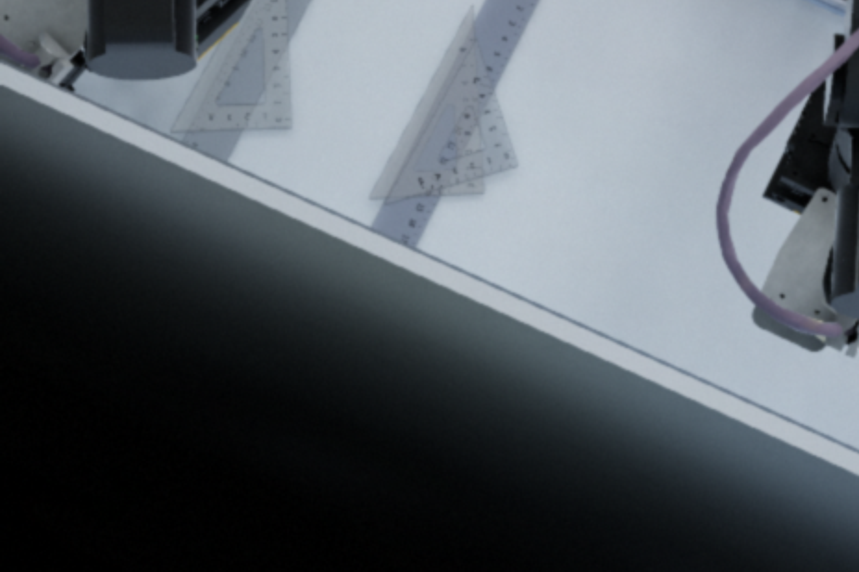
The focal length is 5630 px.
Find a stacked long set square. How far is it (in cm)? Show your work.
Position in the image: (454, 56)
Edges: (377, 199), (473, 20)
Size in pixels = √((473 − 377)² + (199 − 20)²) = 203 px
Real size ≈ 11.8 cm
Distance from the camera = focal length × real size / size in pixels = 5630 × 11.8 / 203 = 327.3 cm
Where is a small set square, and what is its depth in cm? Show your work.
Position in the image: (439, 132)
Edges: (429, 121), (513, 168)
Size in pixels = √((513 − 429)² + (168 − 121)²) = 96 px
Real size ≈ 5.4 cm
Distance from the camera = focal length × real size / size in pixels = 5630 × 5.4 / 96 = 316.7 cm
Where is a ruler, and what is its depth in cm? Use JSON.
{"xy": [513, 0], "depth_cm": 317.8}
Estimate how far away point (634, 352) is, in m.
2.653
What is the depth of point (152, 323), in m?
2.981
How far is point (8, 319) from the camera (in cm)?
312.3
